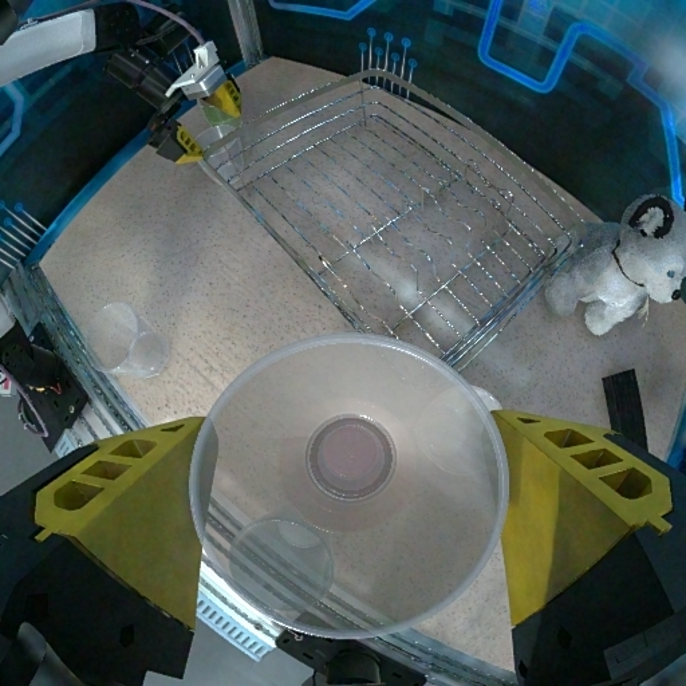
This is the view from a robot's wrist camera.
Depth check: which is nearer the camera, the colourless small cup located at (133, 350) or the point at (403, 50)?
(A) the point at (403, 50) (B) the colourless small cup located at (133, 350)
(B) the colourless small cup located at (133, 350)
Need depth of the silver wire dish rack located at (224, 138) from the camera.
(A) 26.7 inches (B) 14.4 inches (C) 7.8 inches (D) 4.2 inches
(B) 14.4 inches
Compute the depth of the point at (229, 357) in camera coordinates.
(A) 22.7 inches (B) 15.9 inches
(B) 15.9 inches
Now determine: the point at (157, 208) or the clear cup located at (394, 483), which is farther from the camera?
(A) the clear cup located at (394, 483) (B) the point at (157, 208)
(B) the point at (157, 208)
